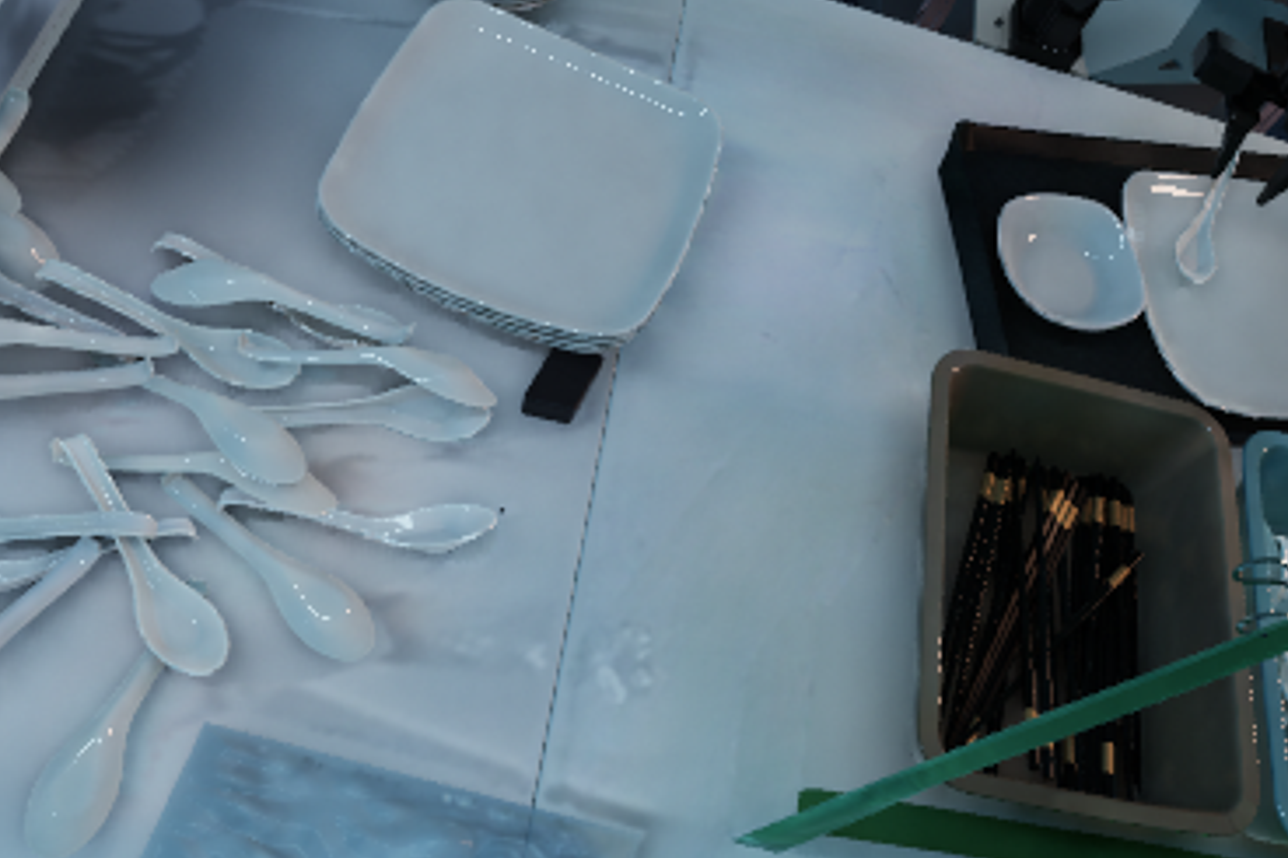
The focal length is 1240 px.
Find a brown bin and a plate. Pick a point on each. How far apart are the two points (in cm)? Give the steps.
Brown bin: pixel (1191, 618), depth: about 85.0 cm
Plate: pixel (582, 194), depth: about 88.3 cm
Offset across the image: about 51.5 cm
Depth offset = 88.3 - 85.0 = 3.3 cm
Total distance = sqrt(offset across the image^2 + depth offset^2) = sqrt(51.5^2 + 3.3^2) = 51.6 cm
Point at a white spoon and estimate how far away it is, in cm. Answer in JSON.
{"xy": [1202, 267], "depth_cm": 106.4}
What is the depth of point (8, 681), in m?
0.673
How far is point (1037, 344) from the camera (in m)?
0.988
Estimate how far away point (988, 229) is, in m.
1.026
